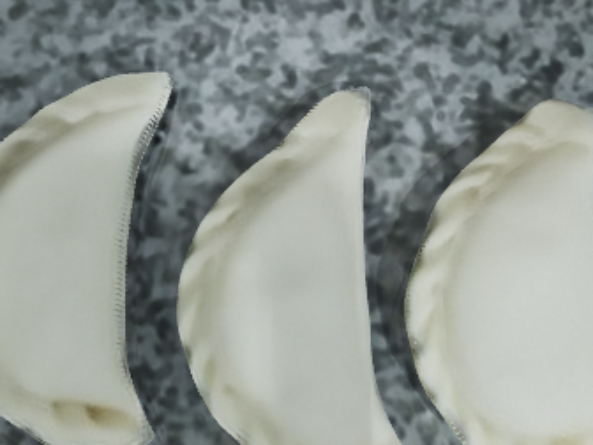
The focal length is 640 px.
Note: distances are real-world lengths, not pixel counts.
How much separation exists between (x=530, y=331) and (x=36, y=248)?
0.12 m

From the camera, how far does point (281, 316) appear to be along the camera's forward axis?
0.500ft

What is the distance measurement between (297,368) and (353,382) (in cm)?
1.4

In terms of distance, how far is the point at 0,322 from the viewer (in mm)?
158

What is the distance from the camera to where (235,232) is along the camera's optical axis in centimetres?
16.8

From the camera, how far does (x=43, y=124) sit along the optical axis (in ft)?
0.57

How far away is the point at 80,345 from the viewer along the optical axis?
0.15 meters

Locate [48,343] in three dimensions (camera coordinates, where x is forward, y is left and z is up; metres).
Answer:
(0.154, 0.058, -0.029)

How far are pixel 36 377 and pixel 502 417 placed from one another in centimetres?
11.3

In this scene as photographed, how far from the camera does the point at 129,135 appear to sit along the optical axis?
17.0 centimetres

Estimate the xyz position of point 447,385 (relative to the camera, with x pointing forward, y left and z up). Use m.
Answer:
(0.153, -0.037, -0.040)

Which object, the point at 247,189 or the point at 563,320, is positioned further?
the point at 247,189

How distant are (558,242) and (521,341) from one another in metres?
0.03

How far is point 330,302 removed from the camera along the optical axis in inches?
5.97

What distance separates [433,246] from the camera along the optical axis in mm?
161

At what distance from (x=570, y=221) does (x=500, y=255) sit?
0.063 feet

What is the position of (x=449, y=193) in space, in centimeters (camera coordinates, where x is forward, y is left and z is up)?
(16.7, -4.0, 0.7)

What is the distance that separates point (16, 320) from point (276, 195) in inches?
2.73

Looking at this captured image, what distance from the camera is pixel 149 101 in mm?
177
